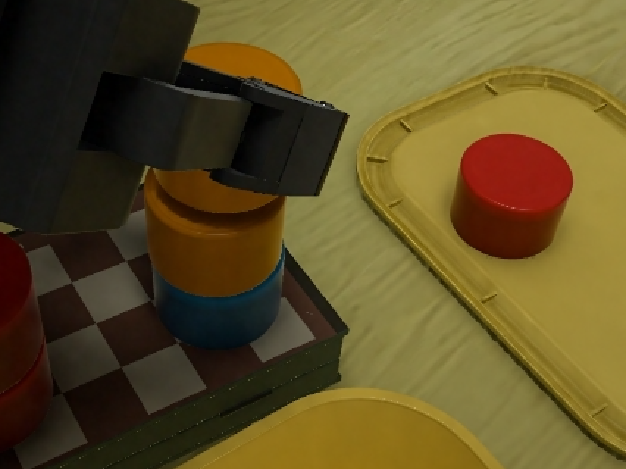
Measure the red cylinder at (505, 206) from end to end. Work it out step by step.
Real span ≈ 6.3 cm
Edges: (489, 255), (529, 136)
Apparent span = √((529 - 489)² + (255 - 136)²) = 126 px
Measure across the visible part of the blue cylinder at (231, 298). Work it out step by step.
Real span ≈ 5.4 cm
Edges: (157, 316), (281, 287)
Apparent span = √((281 - 157)² + (316 - 287)²) = 127 px
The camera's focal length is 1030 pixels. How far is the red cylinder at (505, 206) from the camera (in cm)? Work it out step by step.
Distance = focal length × real span / apparent span = 1030 × 6.3 / 126 = 51.5 cm
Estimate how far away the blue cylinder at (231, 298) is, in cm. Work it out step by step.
Distance = focal length × real span / apparent span = 1030 × 5.4 / 127 = 43.8 cm
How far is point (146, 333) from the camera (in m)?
0.432
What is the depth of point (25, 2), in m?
0.201
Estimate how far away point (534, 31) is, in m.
0.650
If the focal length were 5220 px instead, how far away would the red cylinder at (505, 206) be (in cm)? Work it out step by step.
Distance = focal length × real span / apparent span = 5220 × 6.3 / 126 = 261.0 cm
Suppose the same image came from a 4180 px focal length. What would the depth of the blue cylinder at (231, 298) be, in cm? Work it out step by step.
Distance = focal length × real span / apparent span = 4180 × 5.4 / 127 = 177.7 cm
